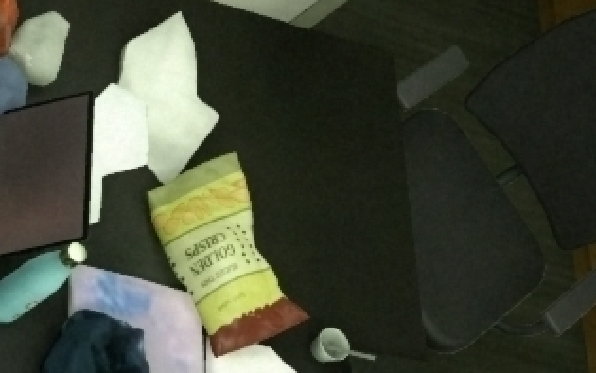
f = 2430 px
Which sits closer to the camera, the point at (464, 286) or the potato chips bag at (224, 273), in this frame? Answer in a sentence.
Between the point at (464, 286) and the potato chips bag at (224, 273), the one more in the foreground is the potato chips bag at (224, 273).
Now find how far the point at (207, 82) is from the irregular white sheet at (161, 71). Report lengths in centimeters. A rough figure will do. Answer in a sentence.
Measured point to point, the irregular white sheet at (161, 71) and the point at (207, 82) are 14 cm apart.
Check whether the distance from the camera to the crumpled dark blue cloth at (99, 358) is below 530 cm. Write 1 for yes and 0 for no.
1
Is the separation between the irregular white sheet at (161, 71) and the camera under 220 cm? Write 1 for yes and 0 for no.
0
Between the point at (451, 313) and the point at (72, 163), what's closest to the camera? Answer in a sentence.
Comparing the point at (451, 313) and the point at (72, 163), the smaller distance from the camera belongs to the point at (72, 163).
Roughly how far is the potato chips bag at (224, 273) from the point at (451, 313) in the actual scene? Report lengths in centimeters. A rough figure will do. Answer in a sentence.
As the crow flies, the potato chips bag at (224, 273) to the point at (451, 313) is 97 cm.
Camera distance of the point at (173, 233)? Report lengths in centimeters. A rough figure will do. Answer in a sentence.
The point at (173, 233) lies at roughly 443 cm from the camera.
